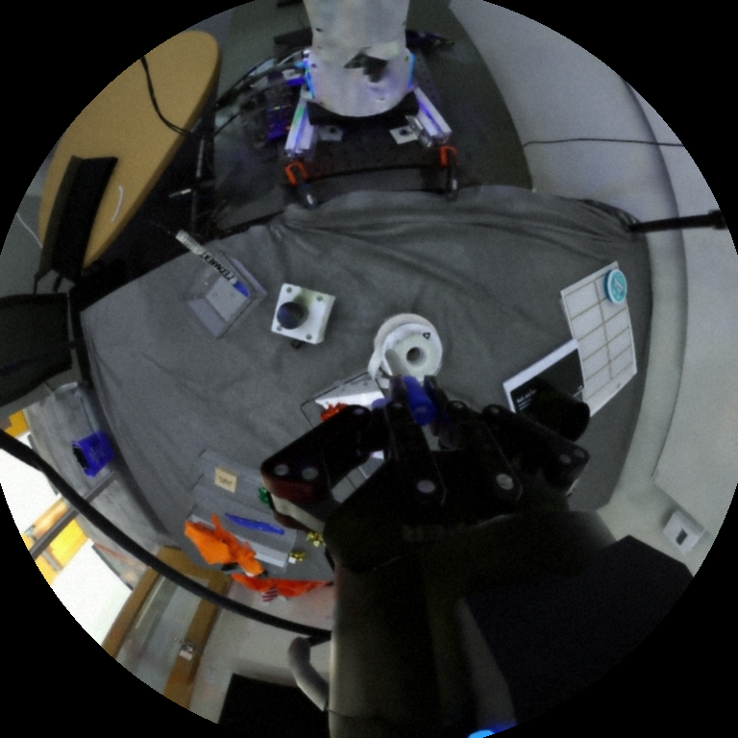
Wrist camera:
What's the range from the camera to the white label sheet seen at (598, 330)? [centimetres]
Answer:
~42.6 centimetres.
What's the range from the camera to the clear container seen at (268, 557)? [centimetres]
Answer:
~49.0 centimetres.
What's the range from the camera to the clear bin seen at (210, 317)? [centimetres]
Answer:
~36.4 centimetres.
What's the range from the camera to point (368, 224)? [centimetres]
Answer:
~36.8 centimetres.
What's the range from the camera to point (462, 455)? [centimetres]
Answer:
~9.2 centimetres.
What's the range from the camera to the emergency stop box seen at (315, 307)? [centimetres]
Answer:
~36.3 centimetres.
